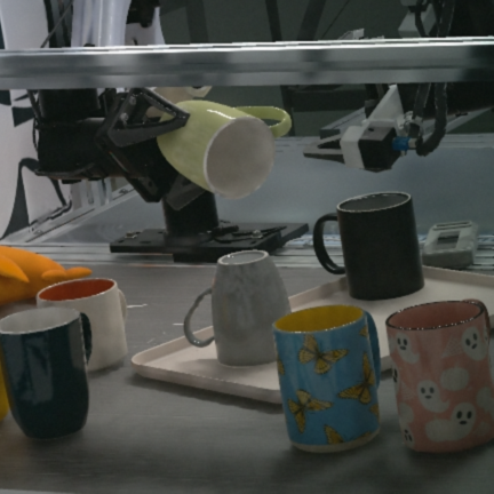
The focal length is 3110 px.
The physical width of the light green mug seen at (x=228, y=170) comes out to 9 centimetres.
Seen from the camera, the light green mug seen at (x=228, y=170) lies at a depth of 302 centimetres.
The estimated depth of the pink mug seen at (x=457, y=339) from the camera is 272 centimetres.
